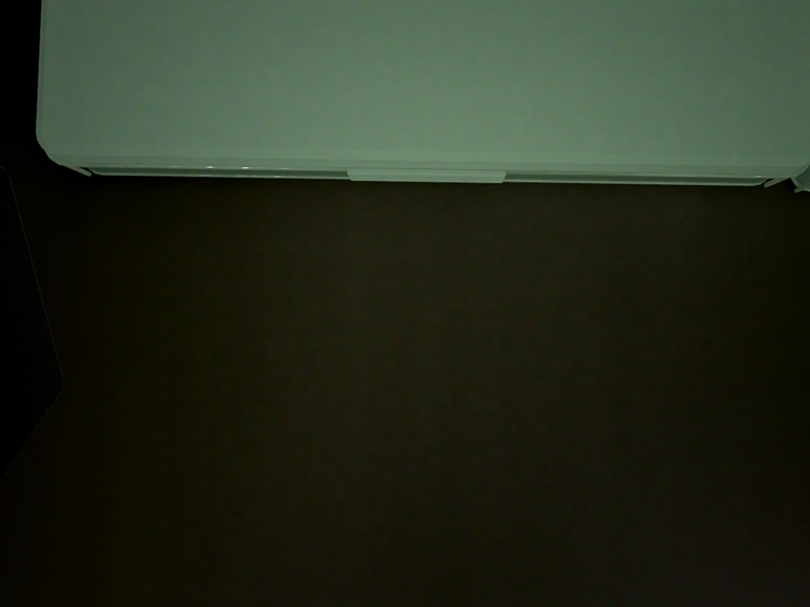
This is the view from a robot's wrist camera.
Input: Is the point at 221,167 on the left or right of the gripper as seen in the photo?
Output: Left.
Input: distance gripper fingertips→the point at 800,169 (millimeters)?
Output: 157 mm.
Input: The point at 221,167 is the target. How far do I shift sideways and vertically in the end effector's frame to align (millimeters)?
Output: 53 mm left, 35 mm down.
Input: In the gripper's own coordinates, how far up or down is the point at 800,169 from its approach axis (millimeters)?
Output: 35 mm down.
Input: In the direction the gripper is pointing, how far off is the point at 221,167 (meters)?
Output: 0.126 m.
